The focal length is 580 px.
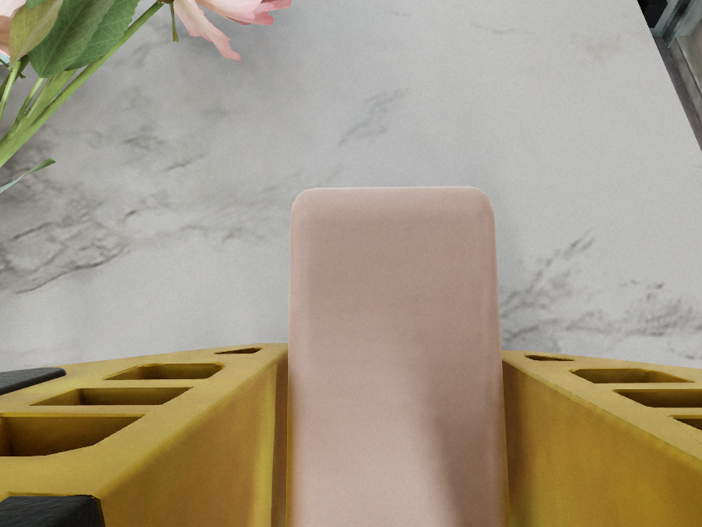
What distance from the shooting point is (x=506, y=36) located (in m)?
0.272

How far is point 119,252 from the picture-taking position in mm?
219

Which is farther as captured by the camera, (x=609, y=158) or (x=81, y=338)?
(x=609, y=158)

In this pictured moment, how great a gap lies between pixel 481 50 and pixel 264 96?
0.340ft

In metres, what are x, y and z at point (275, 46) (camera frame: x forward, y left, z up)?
(0.269, 0.035, 0.101)

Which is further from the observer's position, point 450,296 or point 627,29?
point 627,29

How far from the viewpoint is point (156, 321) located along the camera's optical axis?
206 millimetres

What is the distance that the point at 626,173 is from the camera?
0.234 meters

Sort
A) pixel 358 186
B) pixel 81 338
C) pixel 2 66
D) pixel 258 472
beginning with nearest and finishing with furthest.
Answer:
pixel 258 472 → pixel 81 338 → pixel 358 186 → pixel 2 66

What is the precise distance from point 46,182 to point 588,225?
215 millimetres

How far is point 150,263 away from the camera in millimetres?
217

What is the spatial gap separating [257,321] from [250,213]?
46 mm

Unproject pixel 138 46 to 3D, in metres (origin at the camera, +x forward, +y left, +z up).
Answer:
(0.270, 0.098, 0.101)

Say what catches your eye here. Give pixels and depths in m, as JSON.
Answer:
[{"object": "pink stapler", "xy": [412, 320], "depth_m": 0.065}]

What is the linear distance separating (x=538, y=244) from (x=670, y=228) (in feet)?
0.176

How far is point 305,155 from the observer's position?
23.9 cm

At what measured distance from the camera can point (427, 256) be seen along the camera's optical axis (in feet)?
0.218

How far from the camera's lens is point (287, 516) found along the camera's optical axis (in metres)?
0.064
